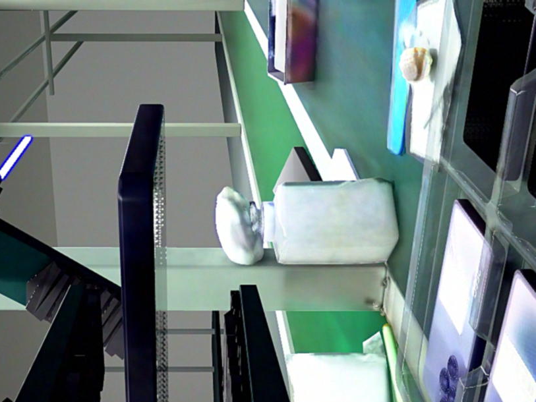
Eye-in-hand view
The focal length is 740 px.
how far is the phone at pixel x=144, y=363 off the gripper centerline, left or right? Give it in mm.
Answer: Left: 6 millimeters.
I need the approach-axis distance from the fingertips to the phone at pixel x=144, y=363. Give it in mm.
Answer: 14 millimeters.
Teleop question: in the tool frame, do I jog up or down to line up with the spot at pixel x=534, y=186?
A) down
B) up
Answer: A) down
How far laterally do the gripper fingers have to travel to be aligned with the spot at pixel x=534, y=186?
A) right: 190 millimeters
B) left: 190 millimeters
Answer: A) right: 190 millimeters
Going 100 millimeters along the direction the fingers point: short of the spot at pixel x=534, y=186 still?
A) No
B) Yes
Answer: B) Yes
